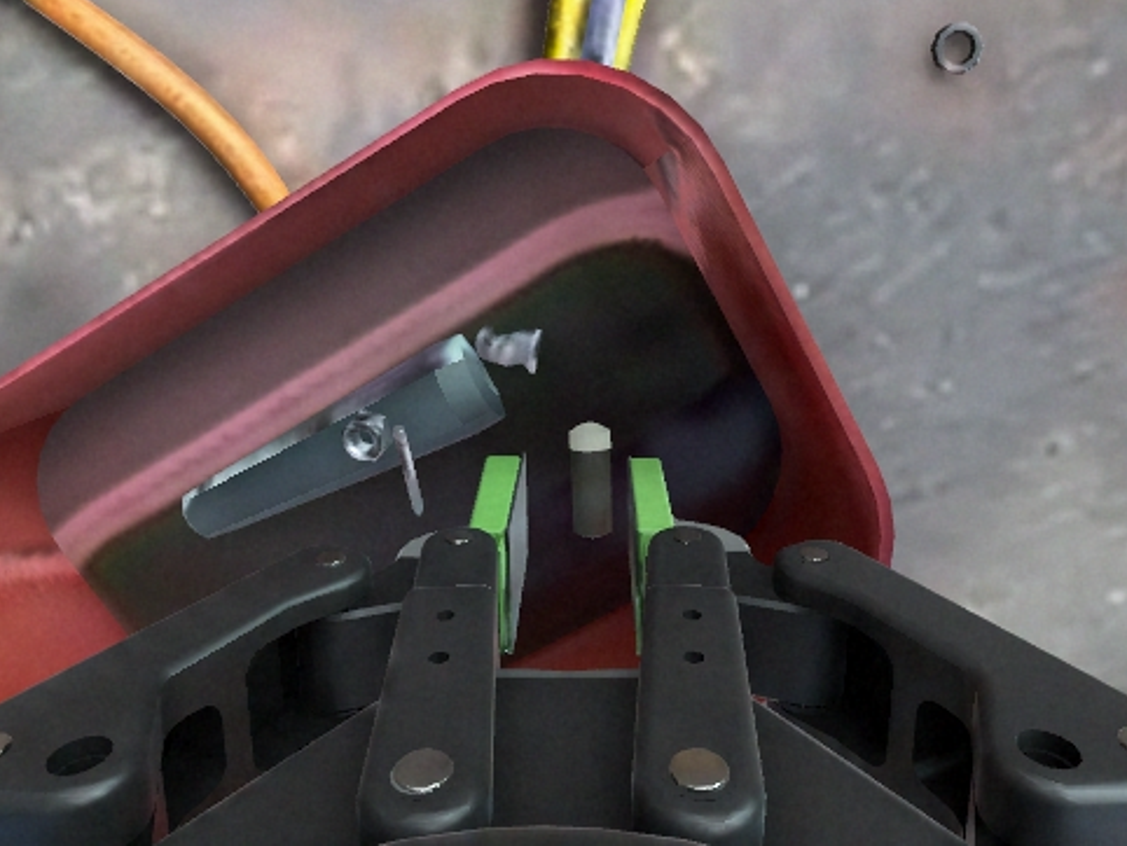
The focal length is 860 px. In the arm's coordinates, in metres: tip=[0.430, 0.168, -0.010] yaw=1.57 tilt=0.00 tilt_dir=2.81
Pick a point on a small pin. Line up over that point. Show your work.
Small pin: at (595, 519)
Where the gripper would land: (578, 464)
Error right in the picture ≈ 0.004 m
Error up in the picture ≈ -0.014 m
Picture right, in the arm's axes = (cos(yaw), sin(yaw)) = (cos(1.57), sin(1.57)) = (0.001, 1.000)
Picture up, in the arm's axes = (-sin(yaw), cos(yaw)) = (-1.000, 0.001)
Move = error right × picture right + error up × picture up = 0.004 × (0.001, 1.000) + (-0.014) × (-1.000, 0.001) = (0.014, 0.004) m
Goal = tip + move = (0.430, 0.168) + (0.014, 0.004) = (0.444, 0.172) m
Distance to move = √(0.014² + 0.004²) = 0.015 m
Lined up before the move (within 0.02 m)? 0.015 < 0.02, so yes
